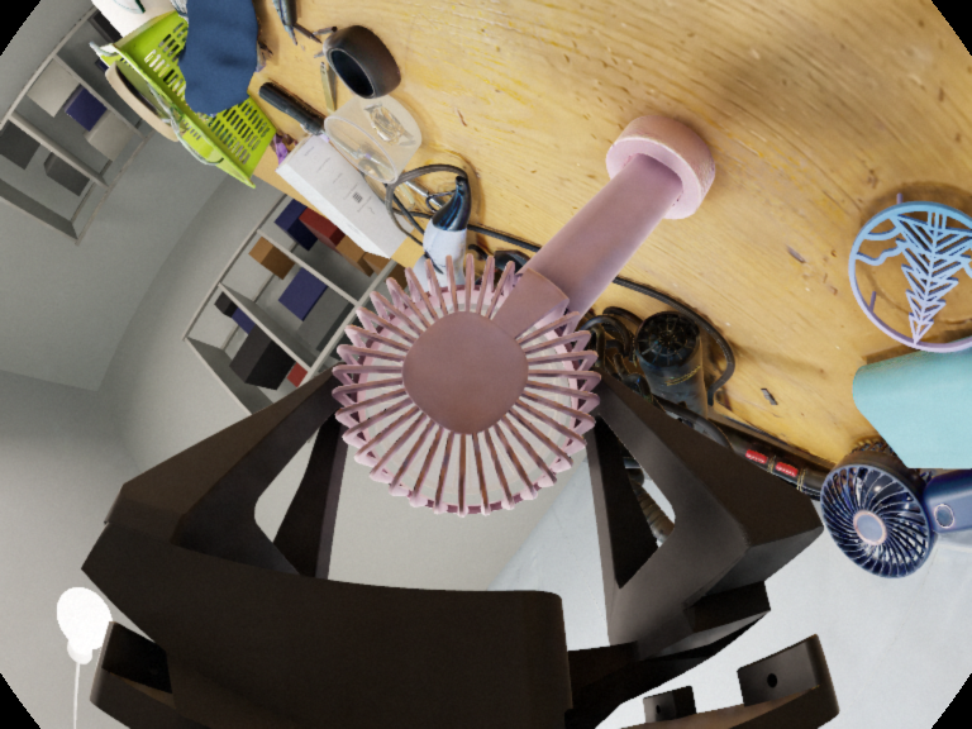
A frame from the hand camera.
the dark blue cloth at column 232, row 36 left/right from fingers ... 16.9cm to the left
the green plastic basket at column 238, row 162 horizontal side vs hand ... Left
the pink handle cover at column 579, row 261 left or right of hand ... Right
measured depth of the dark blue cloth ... 16.7cm
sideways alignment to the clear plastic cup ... 5.5cm to the left
